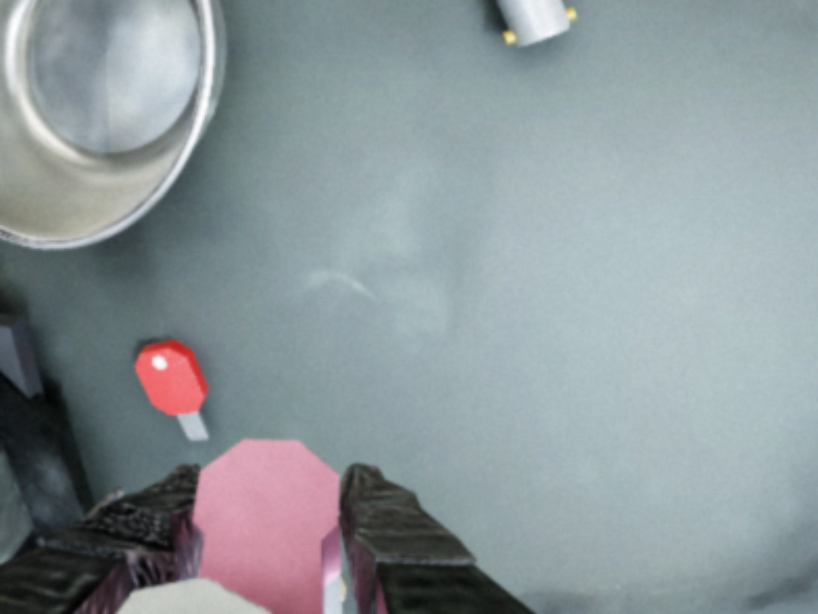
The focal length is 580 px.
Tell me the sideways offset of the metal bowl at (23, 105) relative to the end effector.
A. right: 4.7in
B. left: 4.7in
B.
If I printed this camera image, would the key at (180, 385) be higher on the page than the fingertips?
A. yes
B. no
A.
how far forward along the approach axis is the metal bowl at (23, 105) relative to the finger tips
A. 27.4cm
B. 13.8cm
B.
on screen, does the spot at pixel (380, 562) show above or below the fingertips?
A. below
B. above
A.
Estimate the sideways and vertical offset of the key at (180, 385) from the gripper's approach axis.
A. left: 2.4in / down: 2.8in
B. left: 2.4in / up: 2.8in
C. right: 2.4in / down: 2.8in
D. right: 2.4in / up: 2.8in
A.
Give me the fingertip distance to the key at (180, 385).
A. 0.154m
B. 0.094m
A.
